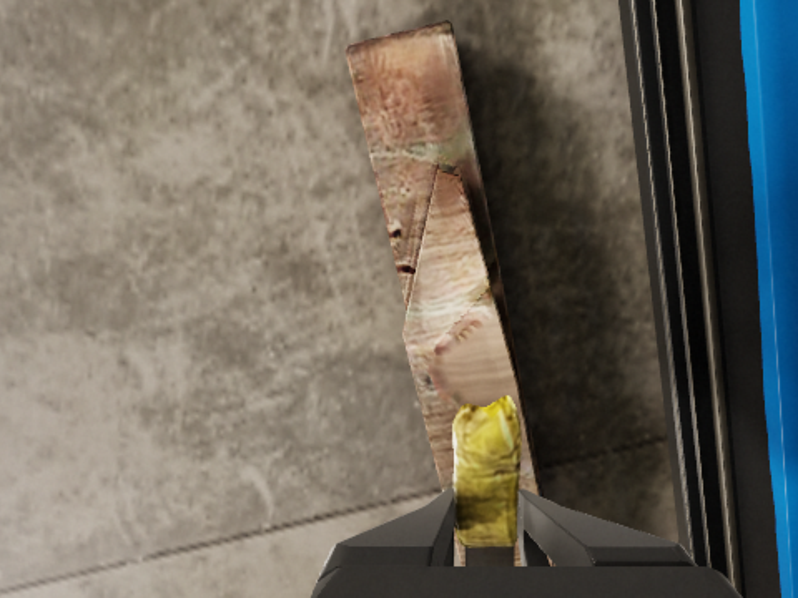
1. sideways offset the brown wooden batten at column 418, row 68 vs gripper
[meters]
Approximately 0.024 m left.
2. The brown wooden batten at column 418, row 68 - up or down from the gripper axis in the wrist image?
In the picture, up.
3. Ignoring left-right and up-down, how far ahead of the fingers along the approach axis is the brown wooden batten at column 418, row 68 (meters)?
0.029 m ahead.
